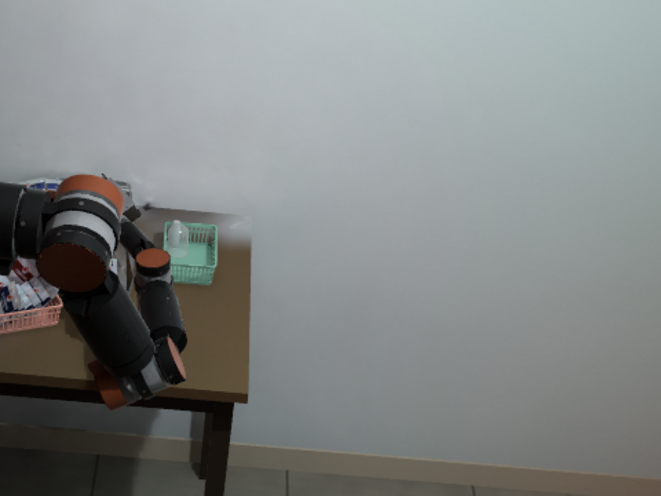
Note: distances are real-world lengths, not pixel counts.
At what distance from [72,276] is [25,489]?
142.8 cm

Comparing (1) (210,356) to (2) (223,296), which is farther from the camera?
(2) (223,296)

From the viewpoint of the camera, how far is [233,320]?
3281 mm

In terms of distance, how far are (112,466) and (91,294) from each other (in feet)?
4.798

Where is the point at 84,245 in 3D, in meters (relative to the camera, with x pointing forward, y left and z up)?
(2.550, 0.410, 0.003)

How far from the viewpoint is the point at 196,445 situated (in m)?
4.032

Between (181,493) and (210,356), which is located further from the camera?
(181,493)

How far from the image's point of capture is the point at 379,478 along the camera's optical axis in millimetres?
4100

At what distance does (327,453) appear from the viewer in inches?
159.80

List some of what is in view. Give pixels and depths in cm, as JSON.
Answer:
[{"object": "pink plastic basket", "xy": [50, 312], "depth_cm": 321.4}, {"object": "green plastic basket", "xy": [203, 256], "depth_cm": 350.0}, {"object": "clear plastic bottle", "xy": [178, 237], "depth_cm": 344.9}]

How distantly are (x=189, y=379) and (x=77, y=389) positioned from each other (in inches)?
9.08

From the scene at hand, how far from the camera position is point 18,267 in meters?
3.279

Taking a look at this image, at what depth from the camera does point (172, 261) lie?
346.6 centimetres

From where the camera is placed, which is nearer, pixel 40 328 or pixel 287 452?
pixel 40 328

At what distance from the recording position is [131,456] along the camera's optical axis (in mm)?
4042

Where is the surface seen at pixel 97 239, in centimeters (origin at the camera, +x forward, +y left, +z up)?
(259.5, 39.6, 1.5)

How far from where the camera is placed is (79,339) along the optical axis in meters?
3.140

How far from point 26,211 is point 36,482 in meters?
1.484
